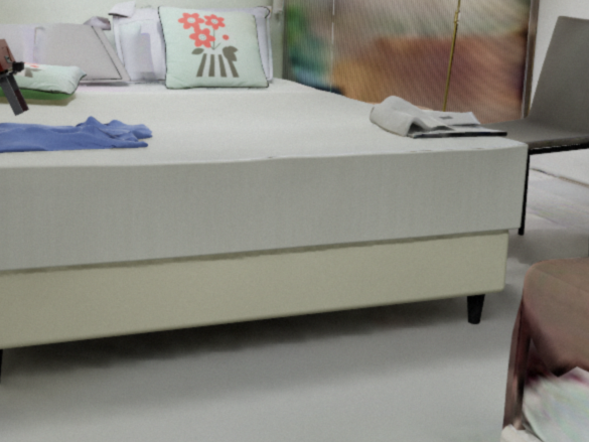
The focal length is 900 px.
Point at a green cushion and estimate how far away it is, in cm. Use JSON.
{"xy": [230, 49], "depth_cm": 366.3}
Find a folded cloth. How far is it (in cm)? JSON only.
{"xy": [438, 126], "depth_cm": 254.5}
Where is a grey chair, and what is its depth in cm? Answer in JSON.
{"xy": [553, 127], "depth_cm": 333.7}
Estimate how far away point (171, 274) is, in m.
2.134
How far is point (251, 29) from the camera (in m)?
3.781
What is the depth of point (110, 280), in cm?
207.8
